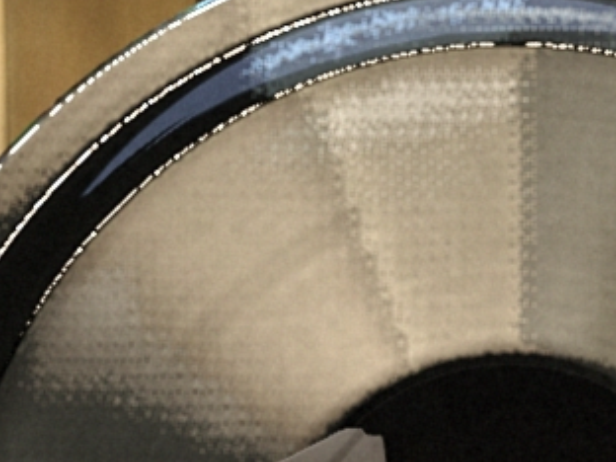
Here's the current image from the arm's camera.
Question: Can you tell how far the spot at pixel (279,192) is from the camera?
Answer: About 11.0 cm.

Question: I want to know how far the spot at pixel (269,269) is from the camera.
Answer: About 10.9 cm.

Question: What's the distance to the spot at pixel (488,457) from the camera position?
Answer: About 10.3 cm.

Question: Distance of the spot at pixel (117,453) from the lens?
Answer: About 10.9 cm.

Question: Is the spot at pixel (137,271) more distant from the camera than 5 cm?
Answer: Yes.

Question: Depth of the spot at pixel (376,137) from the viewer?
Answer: About 10.9 cm.

